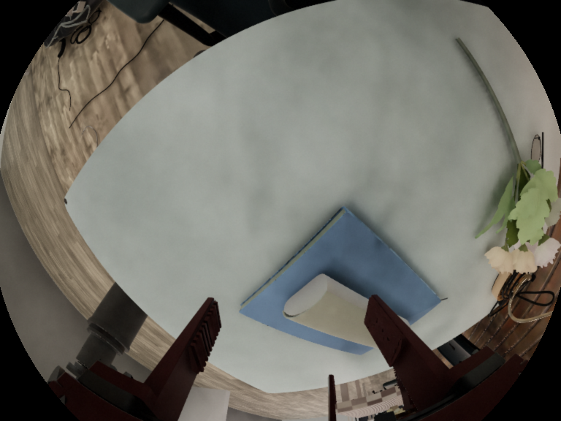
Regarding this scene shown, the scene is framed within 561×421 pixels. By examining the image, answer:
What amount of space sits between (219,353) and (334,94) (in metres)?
0.365

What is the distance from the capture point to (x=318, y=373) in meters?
0.292

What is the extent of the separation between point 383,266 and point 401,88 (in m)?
0.143

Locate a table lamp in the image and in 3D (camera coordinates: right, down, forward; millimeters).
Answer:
[493,289], at (396, 146, 198)

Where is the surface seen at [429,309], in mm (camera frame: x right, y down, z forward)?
(196, 130, 190)

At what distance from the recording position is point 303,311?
14.1 cm

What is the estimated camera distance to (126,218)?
15.4 cm

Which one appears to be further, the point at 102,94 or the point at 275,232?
the point at 102,94

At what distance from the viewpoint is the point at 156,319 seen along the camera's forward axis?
8.93 inches

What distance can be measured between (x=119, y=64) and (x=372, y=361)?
5.021ft

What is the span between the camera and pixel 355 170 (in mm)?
132

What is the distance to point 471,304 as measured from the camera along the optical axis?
0.218m

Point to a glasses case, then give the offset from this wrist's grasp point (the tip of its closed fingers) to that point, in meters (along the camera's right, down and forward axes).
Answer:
(331, 317), offset (0.033, 0.021, 0.031)

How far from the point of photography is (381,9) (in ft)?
0.252

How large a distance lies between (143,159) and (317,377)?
456 millimetres

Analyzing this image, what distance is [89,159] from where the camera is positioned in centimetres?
12.8

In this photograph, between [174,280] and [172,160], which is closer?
[172,160]

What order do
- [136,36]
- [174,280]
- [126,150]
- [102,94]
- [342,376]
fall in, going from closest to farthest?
[126,150] < [174,280] < [342,376] < [136,36] < [102,94]

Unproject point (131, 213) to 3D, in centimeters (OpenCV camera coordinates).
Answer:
(-13.8, 0.3, 15.1)
